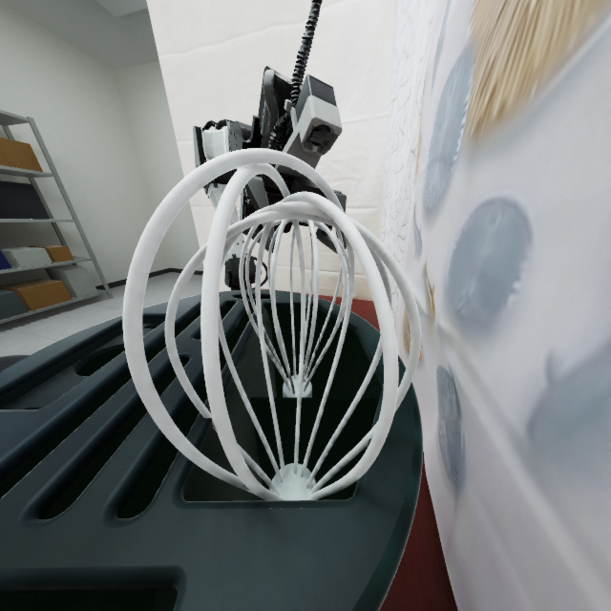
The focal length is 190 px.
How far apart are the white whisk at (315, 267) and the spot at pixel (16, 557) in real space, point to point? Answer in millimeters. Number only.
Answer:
81
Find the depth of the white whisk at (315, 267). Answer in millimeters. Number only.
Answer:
66
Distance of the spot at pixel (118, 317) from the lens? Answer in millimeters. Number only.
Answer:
100
